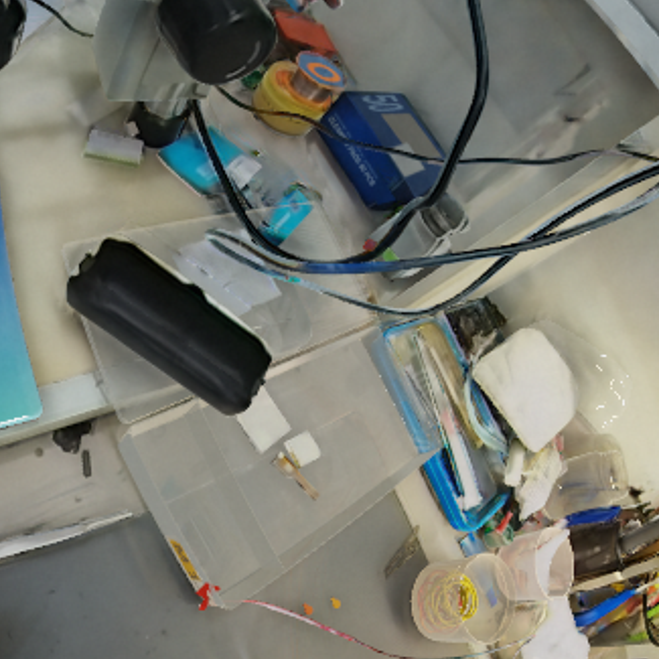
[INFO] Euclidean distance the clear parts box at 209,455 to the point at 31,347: 4 inches
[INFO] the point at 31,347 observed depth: 8 inches
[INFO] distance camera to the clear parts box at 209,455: 10 inches
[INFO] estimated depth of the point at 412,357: 16 inches
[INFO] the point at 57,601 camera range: 8 inches
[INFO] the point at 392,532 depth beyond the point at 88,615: 5 inches
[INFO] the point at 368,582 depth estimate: 12 inches
